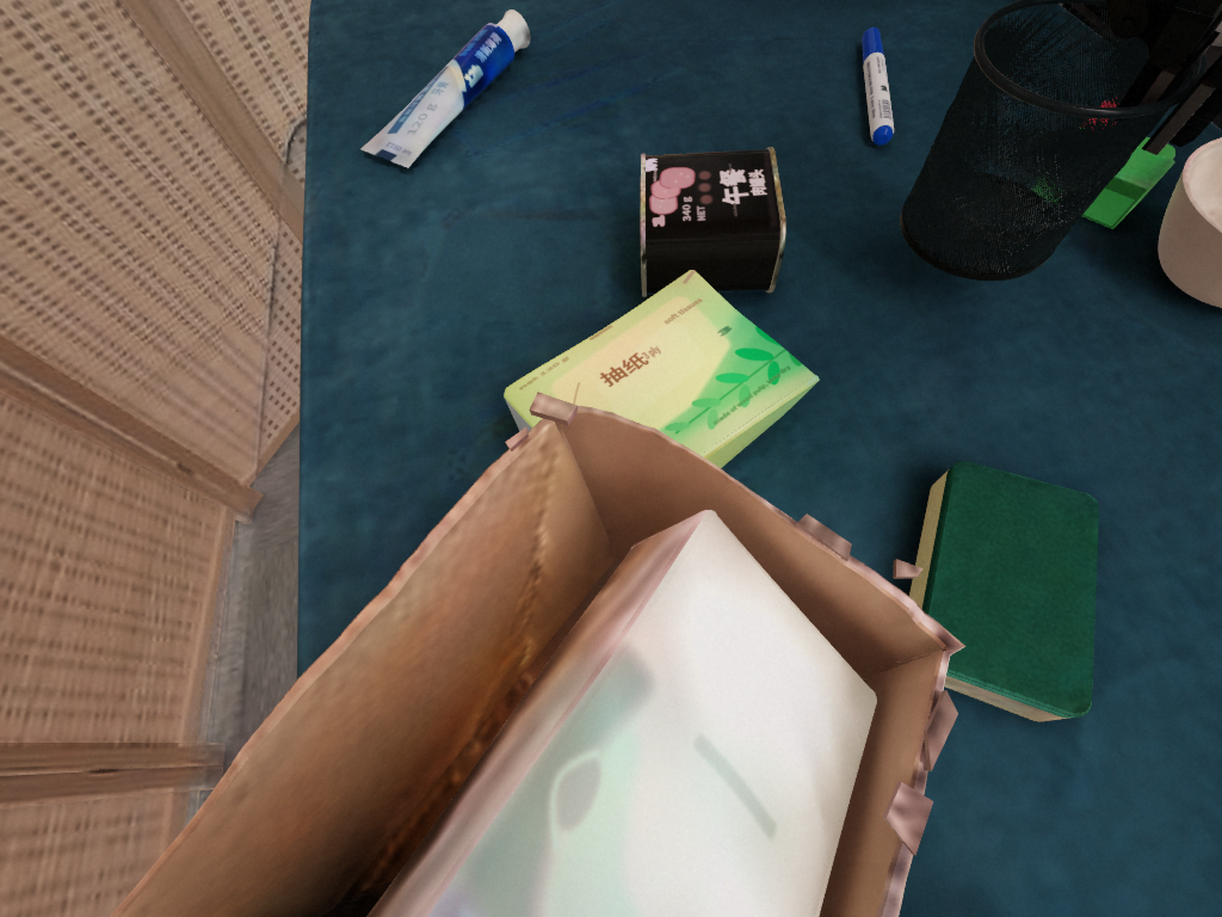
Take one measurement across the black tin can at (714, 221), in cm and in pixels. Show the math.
Real size ≈ 8.7 cm
Opposite edges: (639, 224), (785, 219)
Size in the image = sqrt((785 - 639)^2 + (224 - 219)^2) = 146 px
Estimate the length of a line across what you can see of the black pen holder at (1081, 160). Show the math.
Real size ≈ 8.4 cm
Opposite edges: (965, 74), (1102, 189)
Size in the image = sqrt((1102 - 965)^2 + (189 - 74)^2) = 179 px
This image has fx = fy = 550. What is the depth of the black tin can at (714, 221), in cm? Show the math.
Distance from the camera = focal length * real size / size in the image = 550 * 8.7 / 146 = 32.8 cm
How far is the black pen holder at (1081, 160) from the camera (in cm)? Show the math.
Distance from the camera = focal length * real size / size in the image = 550 * 8.4 / 179 = 25.8 cm
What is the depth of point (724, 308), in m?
0.30
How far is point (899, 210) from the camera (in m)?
0.40
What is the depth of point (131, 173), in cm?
79.6
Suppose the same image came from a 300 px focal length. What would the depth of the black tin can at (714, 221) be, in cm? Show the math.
Distance from the camera = focal length * real size / size in the image = 300 * 8.7 / 146 = 17.9 cm
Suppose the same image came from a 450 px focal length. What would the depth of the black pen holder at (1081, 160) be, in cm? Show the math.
Distance from the camera = focal length * real size / size in the image = 450 * 8.4 / 179 = 21.1 cm
